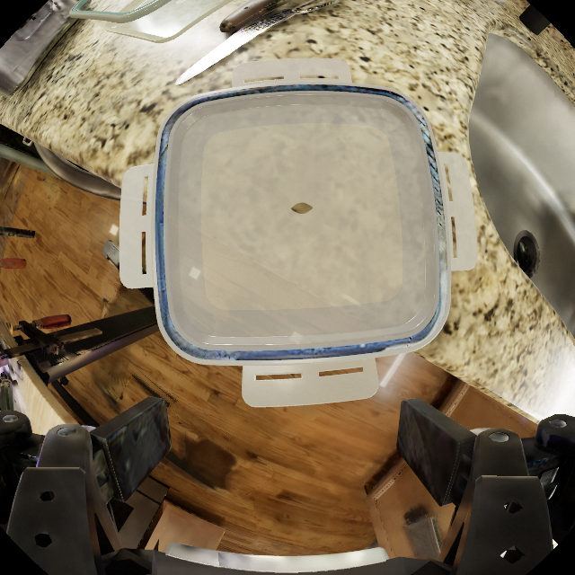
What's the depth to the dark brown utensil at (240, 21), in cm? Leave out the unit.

12.1

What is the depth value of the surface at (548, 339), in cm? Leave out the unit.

14.4

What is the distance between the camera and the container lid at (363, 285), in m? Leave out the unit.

0.140

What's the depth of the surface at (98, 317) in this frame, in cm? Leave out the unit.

108.4

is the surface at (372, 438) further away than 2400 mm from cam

no

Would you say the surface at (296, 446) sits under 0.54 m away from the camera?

no

